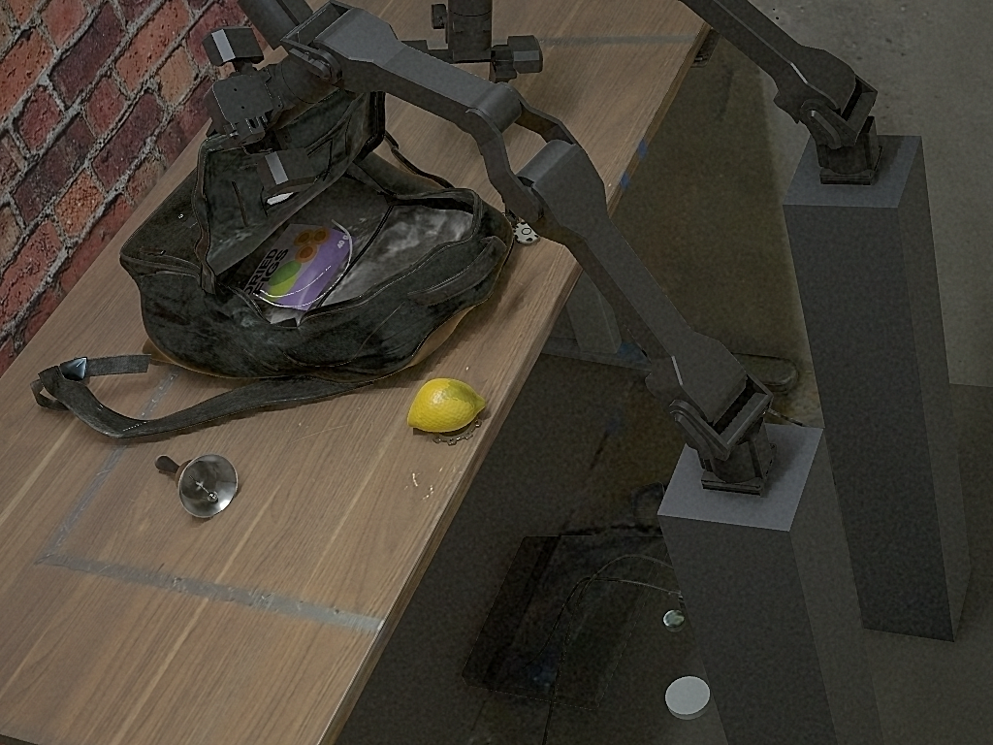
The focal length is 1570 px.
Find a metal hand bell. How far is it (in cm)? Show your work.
Pixel: (203, 487)
Endpoints: (178, 491), (227, 458)
Size in the image = √((227 - 178)² + (491 - 458)²) = 59 px
Physical size ≈ 6.7 cm
Distance = focal length × physical size / size in the image = 1570 × 6.7 / 59 = 178.3 cm
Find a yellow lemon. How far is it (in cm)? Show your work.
Pixel: (438, 415)
Endpoints: (412, 404), (485, 404)
Size in the image = 485 - 412 = 73 px
Physical size ≈ 8.3 cm
Distance = focal length × physical size / size in the image = 1570 × 8.3 / 73 = 178.5 cm
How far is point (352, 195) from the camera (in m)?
2.054
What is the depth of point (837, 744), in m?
1.805
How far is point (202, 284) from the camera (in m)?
1.882
